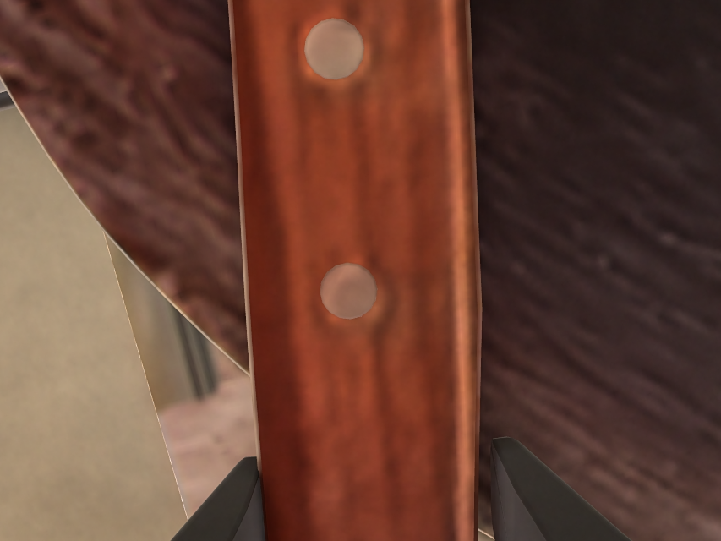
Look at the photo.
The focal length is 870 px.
### How much is the distance from pixel <487, 39> to pixel <626, 350>? In cm, please. Just the number.
4.9

### Based on this photo, what's the distance between pixel <275, 188> and pixel <589, 336>? In cm, please. Just the number.
5.6

### Determine whether pixel <487, 39> is positioned at a distance of less than 6.9 cm from the camera.
No

### How far is pixel <157, 256> from where the picture was taken? In cm, please. Just the number.
12.5

### Need the closer of pixel <275, 188> and pixel <589, 336> to the camera.
pixel <275, 188>

### What's the distance to pixel <671, 293> from the camera position? In cm, please. Just the number.
12.8

### Please tell me the depth of pixel <626, 350> as seen from the camera. In cm, please. Just the number.
12.9

### What's the z-distance of pixel <193, 148> from the camera? In cm, please. Just the number.
12.3

